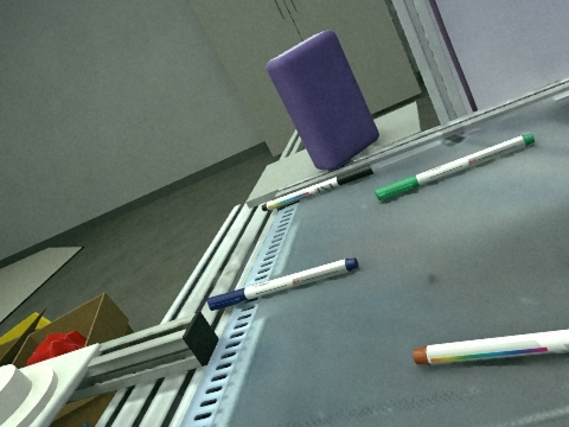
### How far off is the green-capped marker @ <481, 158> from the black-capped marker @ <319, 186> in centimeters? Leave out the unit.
18.4

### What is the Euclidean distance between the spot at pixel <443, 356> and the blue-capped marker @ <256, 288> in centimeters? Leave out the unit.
19.3

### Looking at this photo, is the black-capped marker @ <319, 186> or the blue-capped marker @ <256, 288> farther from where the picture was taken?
black-capped marker

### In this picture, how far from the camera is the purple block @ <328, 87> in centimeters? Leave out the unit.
56.6

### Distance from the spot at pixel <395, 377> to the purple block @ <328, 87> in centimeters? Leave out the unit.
37.6

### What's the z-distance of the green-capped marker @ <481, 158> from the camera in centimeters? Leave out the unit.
43.0

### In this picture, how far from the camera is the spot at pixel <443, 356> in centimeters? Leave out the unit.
25.3

